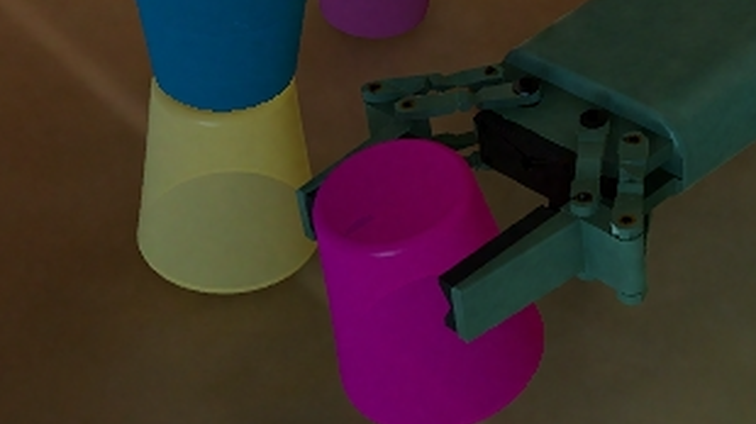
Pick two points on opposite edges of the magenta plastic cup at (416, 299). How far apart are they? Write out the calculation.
True size ~ 10.4 cm
Endpoints: (349, 156), (475, 423)
Size in the image = sqrt((475 - 349)**2 + (423 - 156)**2) = 295 px
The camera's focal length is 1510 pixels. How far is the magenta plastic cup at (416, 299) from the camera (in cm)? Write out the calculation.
Distance = focal length * true size / size in the image = 1510 * 10.4 / 295 = 53.2 cm
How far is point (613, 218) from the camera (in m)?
0.504
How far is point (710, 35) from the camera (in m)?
0.583
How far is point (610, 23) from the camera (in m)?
0.599
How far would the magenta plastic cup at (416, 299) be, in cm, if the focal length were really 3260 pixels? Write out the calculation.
Distance = focal length * true size / size in the image = 3260 * 10.4 / 295 = 114.9 cm
